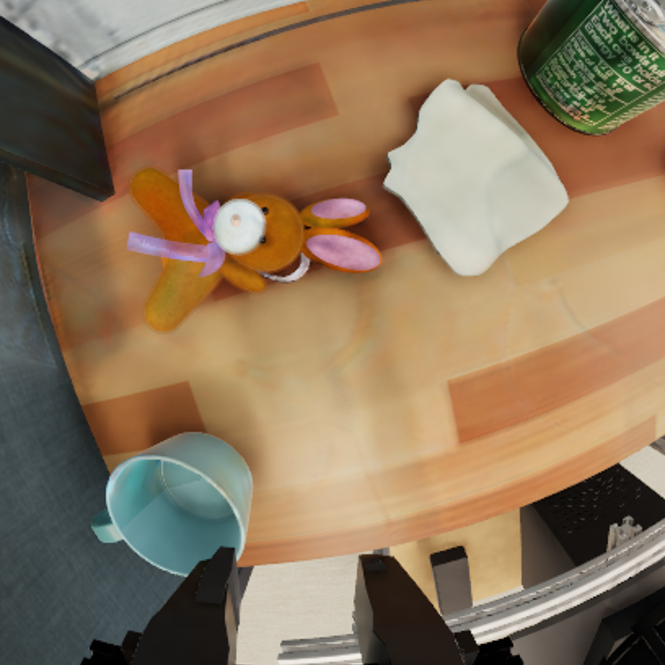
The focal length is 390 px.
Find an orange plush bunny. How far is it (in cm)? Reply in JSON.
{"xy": [271, 245], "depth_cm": 12.7}
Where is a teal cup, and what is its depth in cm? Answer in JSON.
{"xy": [147, 489], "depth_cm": 15.9}
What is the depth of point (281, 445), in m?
0.164
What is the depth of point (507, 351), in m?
0.148
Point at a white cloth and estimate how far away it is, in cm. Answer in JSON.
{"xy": [489, 196], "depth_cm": 13.9}
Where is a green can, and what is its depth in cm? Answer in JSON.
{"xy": [571, 59], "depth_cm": 10.0}
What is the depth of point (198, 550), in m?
0.147
